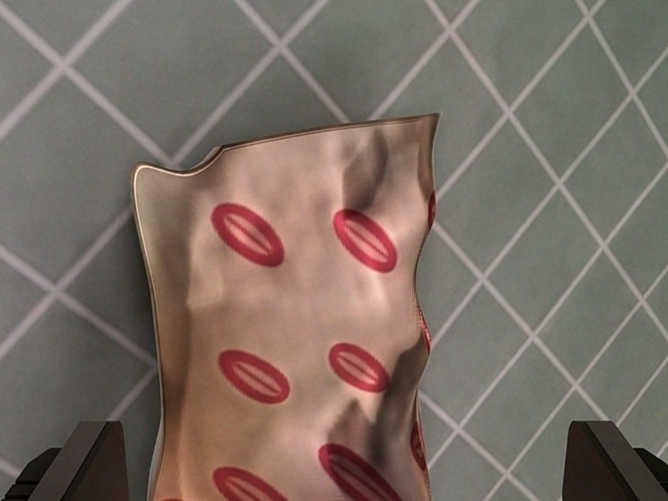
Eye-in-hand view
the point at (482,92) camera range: 25.1 centimeters
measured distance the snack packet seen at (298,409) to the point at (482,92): 12.8 centimeters
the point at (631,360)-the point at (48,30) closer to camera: the point at (48,30)
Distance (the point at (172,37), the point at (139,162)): 5.0 centimeters
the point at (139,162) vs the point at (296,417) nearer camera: the point at (139,162)
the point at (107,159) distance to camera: 19.8 centimeters
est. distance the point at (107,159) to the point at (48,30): 3.6 centimeters
